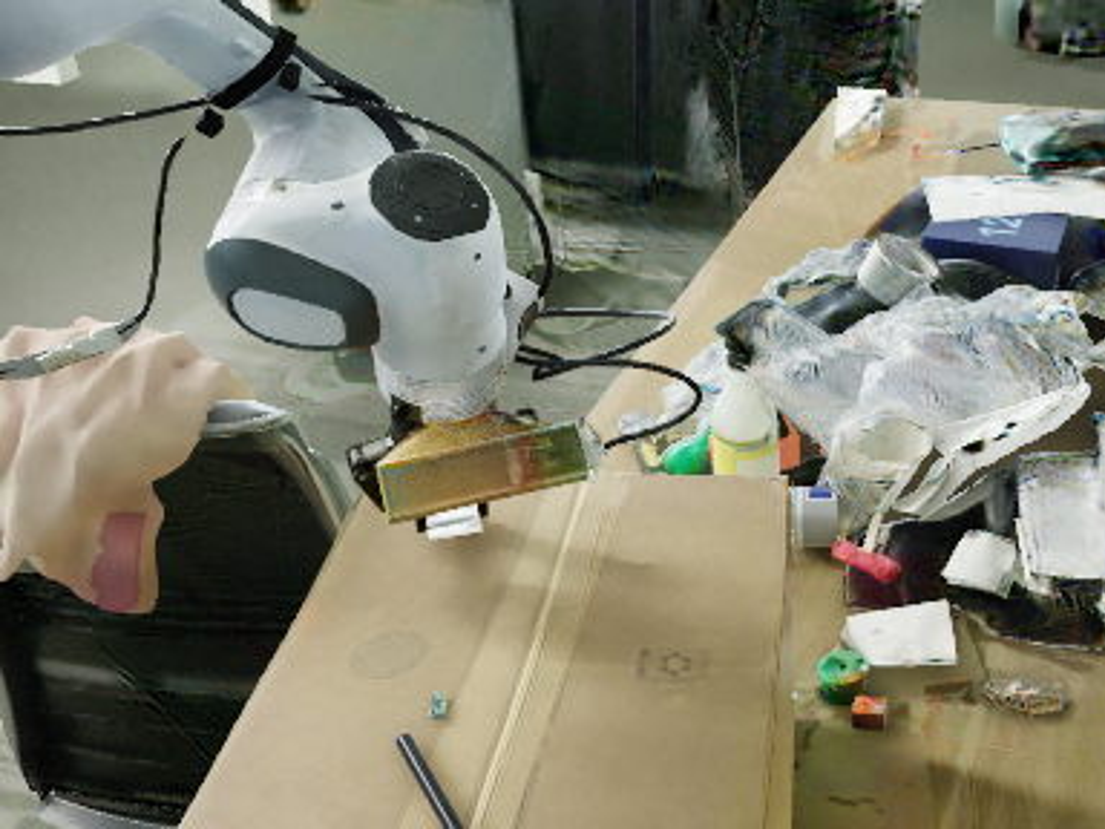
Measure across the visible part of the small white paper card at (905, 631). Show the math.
Physical size ≈ 10.1 cm
Edges: (843, 631), (952, 631)
Size in pixels = 952 − 843 = 109 px
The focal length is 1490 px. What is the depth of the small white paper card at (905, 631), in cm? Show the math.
Distance = focal length × physical size ÷ size in pixels = 1490 × 10.1 ÷ 109 = 138.1 cm
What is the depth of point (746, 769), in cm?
92.3
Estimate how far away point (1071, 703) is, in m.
1.33
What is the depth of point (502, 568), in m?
1.11
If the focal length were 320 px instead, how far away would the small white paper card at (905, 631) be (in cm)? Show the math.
Distance = focal length × physical size ÷ size in pixels = 320 × 10.1 ÷ 109 = 29.7 cm
